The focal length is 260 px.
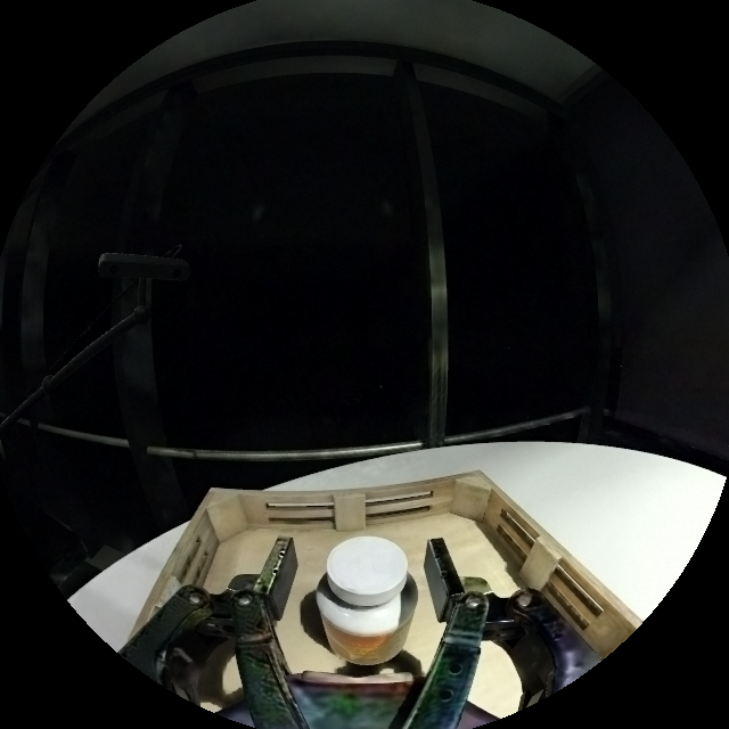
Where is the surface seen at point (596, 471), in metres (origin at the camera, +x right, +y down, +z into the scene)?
(0.369, 0.170, 0.276)

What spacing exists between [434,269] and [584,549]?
0.71 metres

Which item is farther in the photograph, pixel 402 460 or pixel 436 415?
pixel 436 415

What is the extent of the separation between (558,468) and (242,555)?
17.49 inches

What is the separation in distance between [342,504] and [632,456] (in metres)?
0.52

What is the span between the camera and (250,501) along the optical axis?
22.2cm

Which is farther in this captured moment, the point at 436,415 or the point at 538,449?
the point at 436,415

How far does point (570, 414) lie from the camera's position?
2.782 ft

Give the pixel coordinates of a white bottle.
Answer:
[384,624]

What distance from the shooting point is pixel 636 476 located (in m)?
0.22

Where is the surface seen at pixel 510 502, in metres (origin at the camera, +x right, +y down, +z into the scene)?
(0.138, 0.131, 0.197)

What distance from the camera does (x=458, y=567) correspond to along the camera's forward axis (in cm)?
17.6

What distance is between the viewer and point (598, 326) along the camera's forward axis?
814mm

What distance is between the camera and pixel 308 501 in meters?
0.23

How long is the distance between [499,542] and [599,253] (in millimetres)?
1257

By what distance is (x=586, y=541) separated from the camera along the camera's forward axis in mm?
159

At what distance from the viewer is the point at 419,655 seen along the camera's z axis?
0.308 ft

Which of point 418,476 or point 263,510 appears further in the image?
point 418,476
